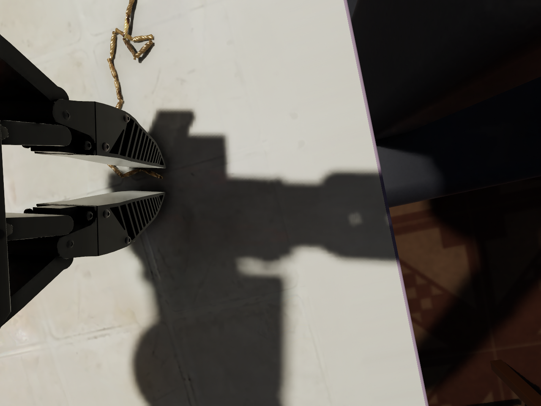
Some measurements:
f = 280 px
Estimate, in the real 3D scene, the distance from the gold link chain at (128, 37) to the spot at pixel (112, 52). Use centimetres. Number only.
1.4
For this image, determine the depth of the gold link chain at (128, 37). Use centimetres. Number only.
16.9
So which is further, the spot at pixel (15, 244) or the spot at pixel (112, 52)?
spot at pixel (112, 52)
